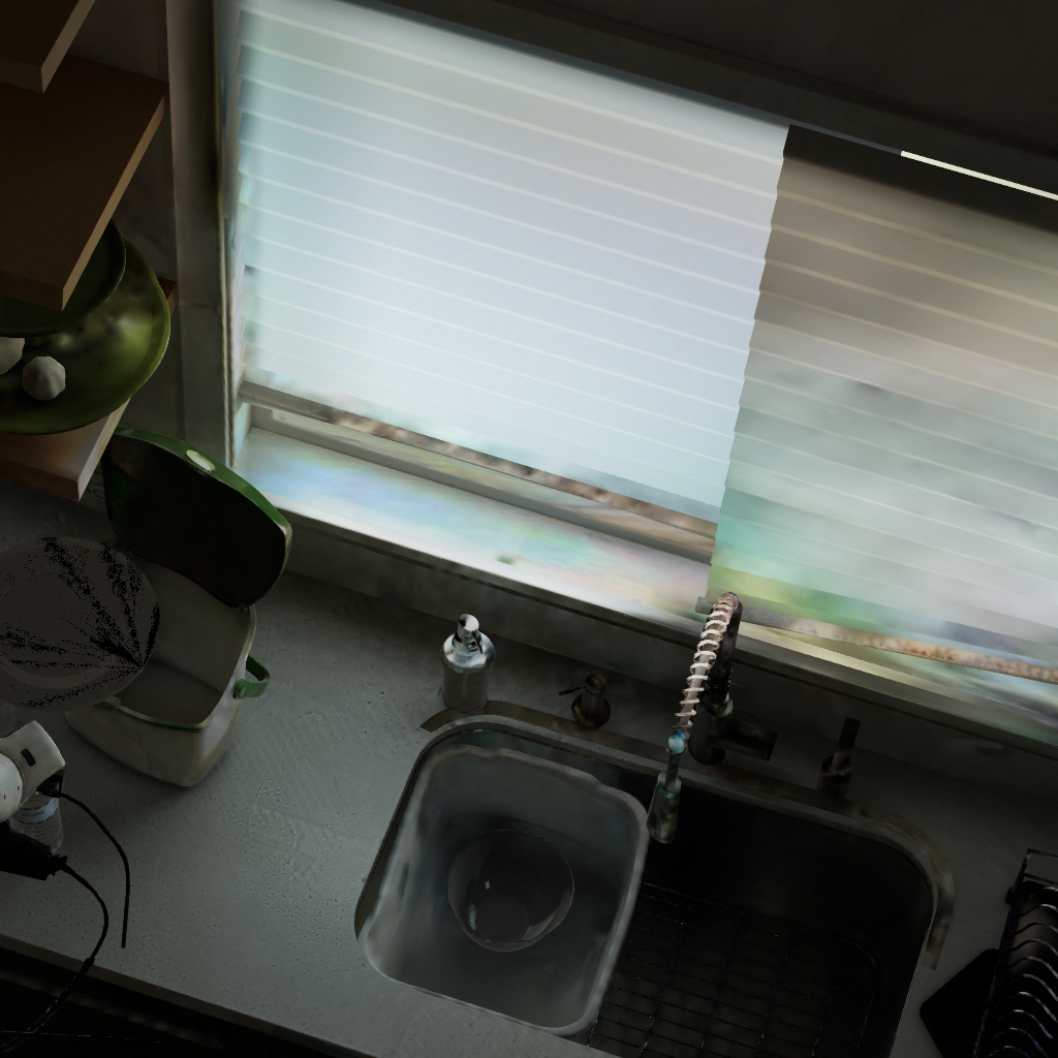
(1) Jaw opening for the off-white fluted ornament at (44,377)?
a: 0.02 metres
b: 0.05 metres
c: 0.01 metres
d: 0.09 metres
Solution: b
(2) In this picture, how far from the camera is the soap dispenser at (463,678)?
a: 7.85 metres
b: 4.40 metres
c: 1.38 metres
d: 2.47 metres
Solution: b
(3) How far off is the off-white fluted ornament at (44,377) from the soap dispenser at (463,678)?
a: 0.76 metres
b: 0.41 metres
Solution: a
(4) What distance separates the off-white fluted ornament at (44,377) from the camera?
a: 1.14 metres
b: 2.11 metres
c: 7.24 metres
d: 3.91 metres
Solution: d
